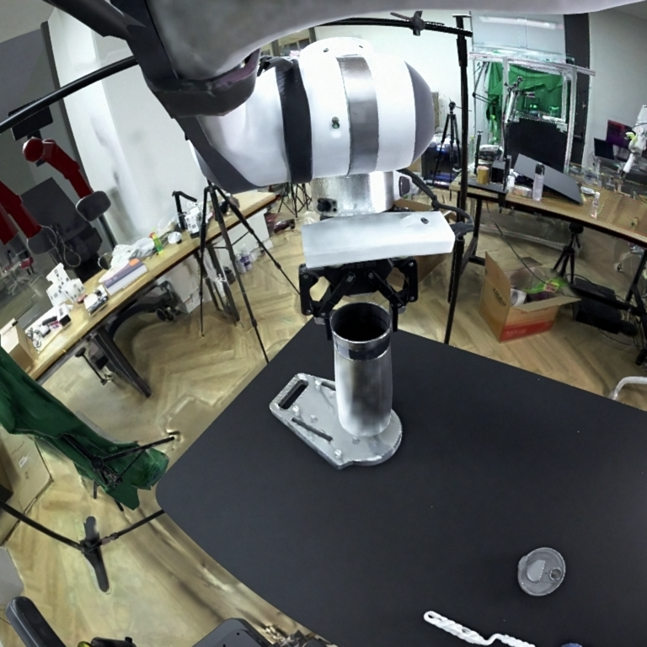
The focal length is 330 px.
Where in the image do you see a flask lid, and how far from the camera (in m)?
[537, 573], 0.337 m

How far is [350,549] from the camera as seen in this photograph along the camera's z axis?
456 millimetres

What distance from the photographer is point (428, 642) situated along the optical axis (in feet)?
1.012

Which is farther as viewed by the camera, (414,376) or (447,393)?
(414,376)

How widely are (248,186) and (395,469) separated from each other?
21.32 inches

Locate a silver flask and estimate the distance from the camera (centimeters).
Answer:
[372,400], 47.2 centimeters

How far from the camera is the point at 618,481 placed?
411mm

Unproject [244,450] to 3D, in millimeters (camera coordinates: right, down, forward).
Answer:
(-165, 265, 632)

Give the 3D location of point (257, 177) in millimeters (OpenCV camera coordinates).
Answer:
(-46, -101, 207)

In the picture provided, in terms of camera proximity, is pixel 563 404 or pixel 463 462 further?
pixel 563 404

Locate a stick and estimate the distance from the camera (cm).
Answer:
(446, 622), 31.6 cm

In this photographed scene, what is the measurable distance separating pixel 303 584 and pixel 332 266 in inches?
19.66

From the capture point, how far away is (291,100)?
163mm

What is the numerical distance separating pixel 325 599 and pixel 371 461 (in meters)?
0.268

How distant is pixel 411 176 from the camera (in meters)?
0.360

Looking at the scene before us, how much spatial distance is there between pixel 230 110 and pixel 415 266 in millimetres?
303

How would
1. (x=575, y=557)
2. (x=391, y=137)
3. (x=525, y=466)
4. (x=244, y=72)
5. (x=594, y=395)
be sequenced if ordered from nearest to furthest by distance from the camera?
1. (x=244, y=72)
2. (x=391, y=137)
3. (x=575, y=557)
4. (x=525, y=466)
5. (x=594, y=395)

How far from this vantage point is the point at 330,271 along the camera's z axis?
370mm

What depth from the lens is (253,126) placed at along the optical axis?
169 millimetres

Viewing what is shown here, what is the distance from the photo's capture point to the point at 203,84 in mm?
82
